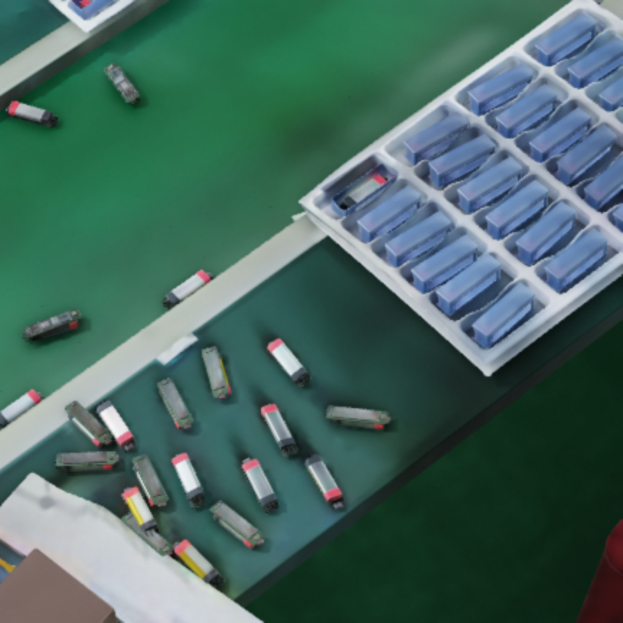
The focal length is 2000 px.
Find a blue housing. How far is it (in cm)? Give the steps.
Position in the image: (465, 155)
Opposite edges: (429, 177), (494, 145)
Apparent size = √((494 - 429)² + (177 - 145)²) = 72 px
Actual size ≈ 8.3 cm
Depth = focal length · actual size / apparent size = 2000 · 8.3 / 72 = 230.6 cm
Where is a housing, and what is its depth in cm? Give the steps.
Position in the image: (515, 78)
Opposite edges: (468, 106), (531, 73)
Apparent size = √((531 - 468)² + (106 - 73)²) = 71 px
Actual size ≈ 8.4 cm
Depth = focal length · actual size / apparent size = 2000 · 8.4 / 71 = 236.6 cm
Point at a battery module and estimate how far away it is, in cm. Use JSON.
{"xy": [290, 447], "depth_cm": 218.7}
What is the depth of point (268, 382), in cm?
224.4
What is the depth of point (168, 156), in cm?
248.6
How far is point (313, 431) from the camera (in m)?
2.199
